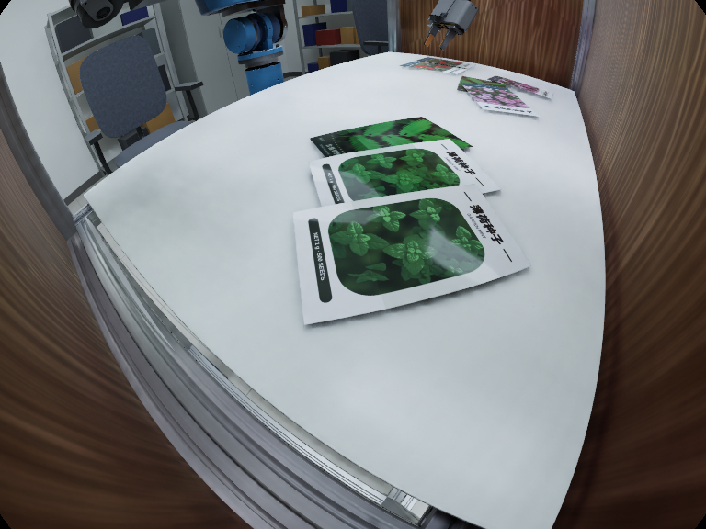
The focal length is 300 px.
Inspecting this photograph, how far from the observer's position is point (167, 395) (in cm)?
19.1

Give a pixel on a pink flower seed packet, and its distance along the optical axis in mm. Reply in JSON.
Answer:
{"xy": [506, 101], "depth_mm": 466}

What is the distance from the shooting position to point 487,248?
0.21 m

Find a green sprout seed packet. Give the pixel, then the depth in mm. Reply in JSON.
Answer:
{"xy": [356, 239], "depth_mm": 223}

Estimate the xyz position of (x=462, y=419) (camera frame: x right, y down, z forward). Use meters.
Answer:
(0.058, 0.082, 0.136)

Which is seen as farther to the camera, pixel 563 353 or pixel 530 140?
pixel 530 140

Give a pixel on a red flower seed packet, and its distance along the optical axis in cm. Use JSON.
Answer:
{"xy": [451, 69], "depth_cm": 67.5}

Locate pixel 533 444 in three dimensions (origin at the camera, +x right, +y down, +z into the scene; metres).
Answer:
(0.097, 0.097, 0.119)

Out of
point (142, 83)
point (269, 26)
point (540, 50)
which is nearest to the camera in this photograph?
point (269, 26)

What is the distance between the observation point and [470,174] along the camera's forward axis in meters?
0.28

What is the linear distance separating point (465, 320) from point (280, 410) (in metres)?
0.12

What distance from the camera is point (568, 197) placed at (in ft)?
0.85

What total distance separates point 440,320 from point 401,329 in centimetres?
2.6

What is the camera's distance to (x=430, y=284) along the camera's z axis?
0.19 metres

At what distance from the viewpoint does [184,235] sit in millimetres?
254

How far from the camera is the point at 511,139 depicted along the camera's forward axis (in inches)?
14.01

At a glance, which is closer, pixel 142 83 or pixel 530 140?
pixel 530 140

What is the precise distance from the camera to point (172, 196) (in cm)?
30.7

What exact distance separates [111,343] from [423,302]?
29.4cm

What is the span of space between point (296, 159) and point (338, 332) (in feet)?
0.77
